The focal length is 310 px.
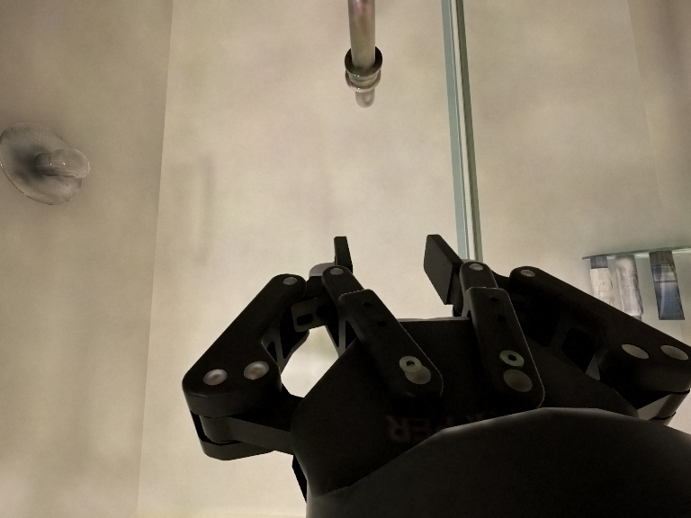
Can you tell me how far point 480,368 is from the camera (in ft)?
0.27

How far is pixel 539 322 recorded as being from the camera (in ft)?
0.41

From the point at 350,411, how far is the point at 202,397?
0.04 metres

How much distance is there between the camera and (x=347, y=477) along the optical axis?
0.188 feet

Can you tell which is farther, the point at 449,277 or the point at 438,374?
the point at 449,277

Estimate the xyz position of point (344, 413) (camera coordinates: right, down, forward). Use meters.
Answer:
(0.000, 0.035, 0.070)

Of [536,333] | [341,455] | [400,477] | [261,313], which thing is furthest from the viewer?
[536,333]

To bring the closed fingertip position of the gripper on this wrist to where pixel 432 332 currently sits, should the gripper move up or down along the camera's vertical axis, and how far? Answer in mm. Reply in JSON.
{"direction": "down", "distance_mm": 28}

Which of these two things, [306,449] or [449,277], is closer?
[306,449]

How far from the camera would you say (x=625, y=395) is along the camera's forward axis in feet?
0.27

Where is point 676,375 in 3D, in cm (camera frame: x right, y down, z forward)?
(8.5, 3.0, 8.0)

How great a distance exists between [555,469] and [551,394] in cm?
4.7

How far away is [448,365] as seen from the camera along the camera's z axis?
8.3 cm

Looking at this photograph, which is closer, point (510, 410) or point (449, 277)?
point (510, 410)

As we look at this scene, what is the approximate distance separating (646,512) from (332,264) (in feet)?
0.39

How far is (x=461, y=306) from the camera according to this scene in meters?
0.13

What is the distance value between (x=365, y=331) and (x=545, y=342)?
0.08 meters

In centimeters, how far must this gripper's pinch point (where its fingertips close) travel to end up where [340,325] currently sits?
7.5

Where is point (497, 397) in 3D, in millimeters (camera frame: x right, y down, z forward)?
(35, 31, 71)

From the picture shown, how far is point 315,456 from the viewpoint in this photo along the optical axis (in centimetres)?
6.3

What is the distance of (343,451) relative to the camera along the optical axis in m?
0.06

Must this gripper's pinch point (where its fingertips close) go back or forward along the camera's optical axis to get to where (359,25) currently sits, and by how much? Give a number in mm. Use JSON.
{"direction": "forward", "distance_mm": 43}

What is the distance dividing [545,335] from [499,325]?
53 millimetres

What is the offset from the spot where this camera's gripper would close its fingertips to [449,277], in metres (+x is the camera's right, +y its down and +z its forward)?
(0.024, 0.014, -0.034)

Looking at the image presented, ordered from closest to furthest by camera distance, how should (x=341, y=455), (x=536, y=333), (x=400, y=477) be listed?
(x=400, y=477) < (x=341, y=455) < (x=536, y=333)

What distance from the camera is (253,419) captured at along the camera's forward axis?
76 millimetres

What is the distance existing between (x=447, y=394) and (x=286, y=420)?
40 mm
